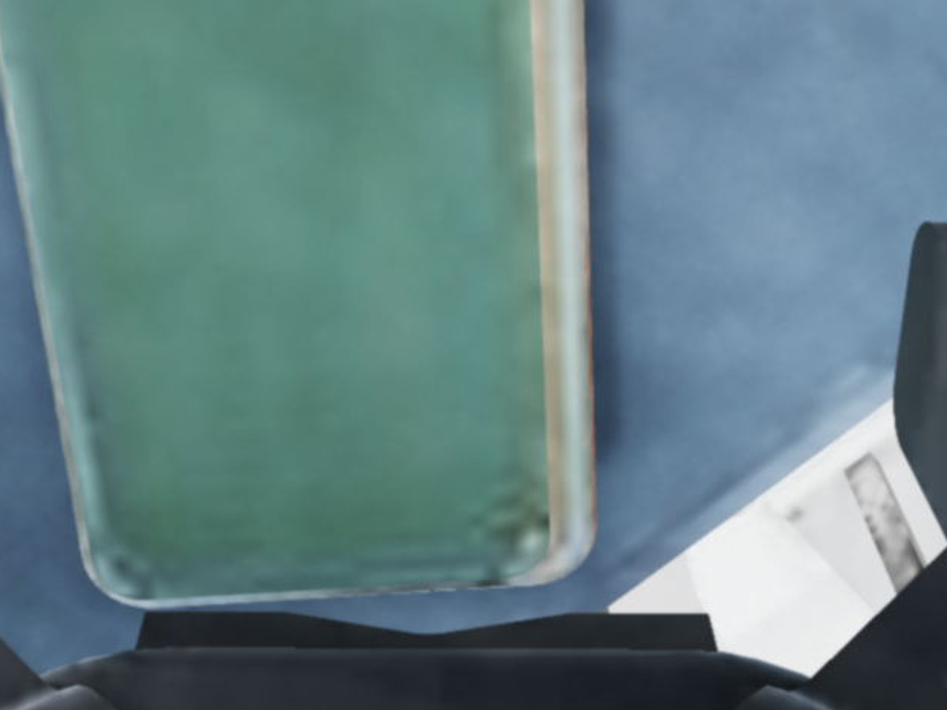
Input: How far the fingers are from pixel (263, 216)?
[A] 0.106 metres
[B] 0.171 metres
[C] 0.066 metres
Output: [C]
Input: How far forward, along the gripper's axis, is pixel (511, 173) from the tips of the jaws?
[A] 0.059 metres
[B] 0.041 metres
Output: [A]
Input: Tell me if the tool tip is pointed at pixel (511, 173) with no more than 0.03 metres of miss.
[A] Yes
[B] No
Output: [A]
